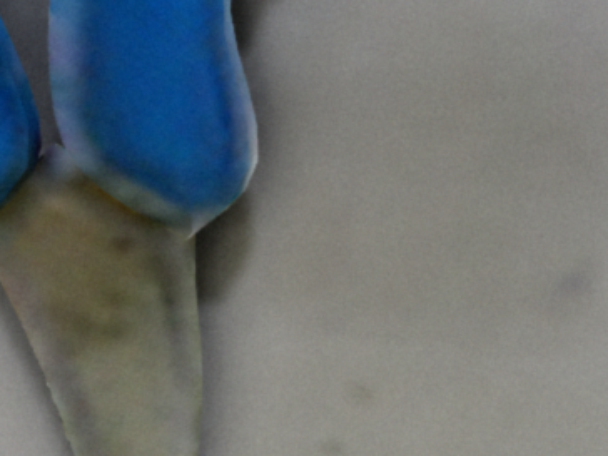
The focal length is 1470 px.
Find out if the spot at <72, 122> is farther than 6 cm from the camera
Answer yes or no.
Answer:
Yes.
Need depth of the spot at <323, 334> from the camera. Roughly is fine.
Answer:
Somewhere near 13 cm.
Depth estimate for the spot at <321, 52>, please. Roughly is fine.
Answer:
About 12 cm from the camera.
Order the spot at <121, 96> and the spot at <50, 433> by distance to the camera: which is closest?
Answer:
Looks like the spot at <121, 96>.
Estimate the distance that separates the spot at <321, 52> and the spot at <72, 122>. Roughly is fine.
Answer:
approx 2 cm
